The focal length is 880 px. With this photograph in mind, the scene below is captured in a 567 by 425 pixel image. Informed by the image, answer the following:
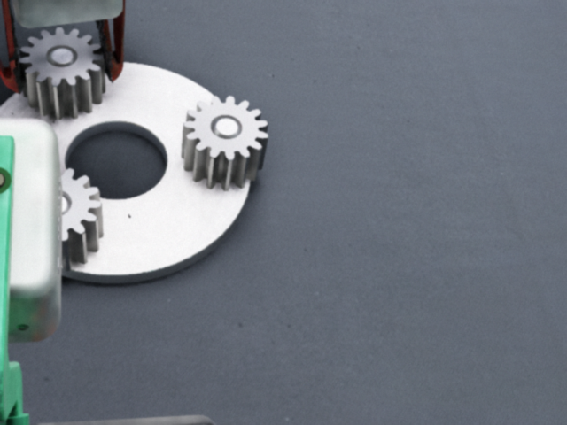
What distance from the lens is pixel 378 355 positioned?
408 millimetres

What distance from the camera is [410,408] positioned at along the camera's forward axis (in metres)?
0.394

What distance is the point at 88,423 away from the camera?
0.183 m

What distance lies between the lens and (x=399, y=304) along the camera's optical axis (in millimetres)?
426

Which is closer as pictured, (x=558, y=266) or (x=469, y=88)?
(x=558, y=266)

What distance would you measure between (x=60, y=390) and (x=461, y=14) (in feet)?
1.126

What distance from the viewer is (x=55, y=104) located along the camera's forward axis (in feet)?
1.454

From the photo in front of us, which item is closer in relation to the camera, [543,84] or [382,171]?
[382,171]

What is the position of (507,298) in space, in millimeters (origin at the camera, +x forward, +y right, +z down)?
(436, 111, 43)

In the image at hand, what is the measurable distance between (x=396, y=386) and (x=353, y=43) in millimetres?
223

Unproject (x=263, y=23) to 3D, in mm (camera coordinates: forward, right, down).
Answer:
(528, -12, -114)

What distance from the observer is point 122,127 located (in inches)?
18.20

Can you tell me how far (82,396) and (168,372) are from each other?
3.8 centimetres

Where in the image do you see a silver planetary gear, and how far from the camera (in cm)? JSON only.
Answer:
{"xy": [75, 92], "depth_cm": 43.9}

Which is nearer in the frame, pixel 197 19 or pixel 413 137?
pixel 413 137

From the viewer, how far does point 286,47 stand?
519 mm

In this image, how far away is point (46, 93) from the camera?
0.442m

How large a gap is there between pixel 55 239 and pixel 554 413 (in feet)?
0.983
